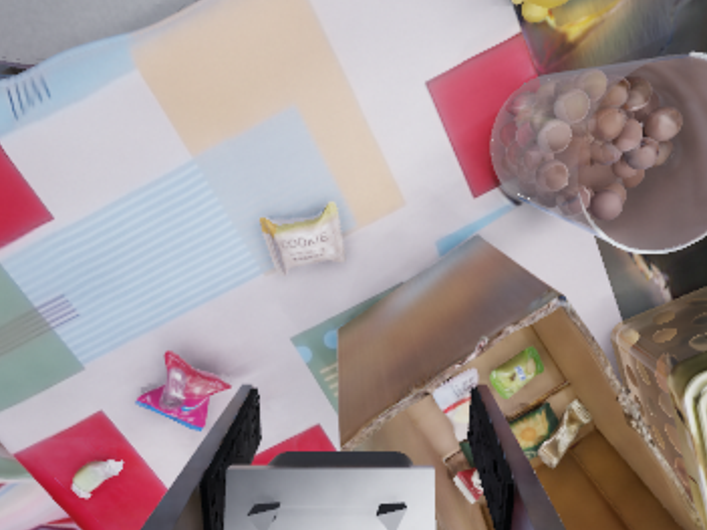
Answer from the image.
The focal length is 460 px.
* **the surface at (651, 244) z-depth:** 251 millimeters
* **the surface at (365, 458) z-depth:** 71 millimeters
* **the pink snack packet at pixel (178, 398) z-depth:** 377 millimeters
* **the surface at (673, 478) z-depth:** 266 millimeters
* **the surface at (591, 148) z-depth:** 294 millimeters
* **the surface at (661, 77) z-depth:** 268 millimeters
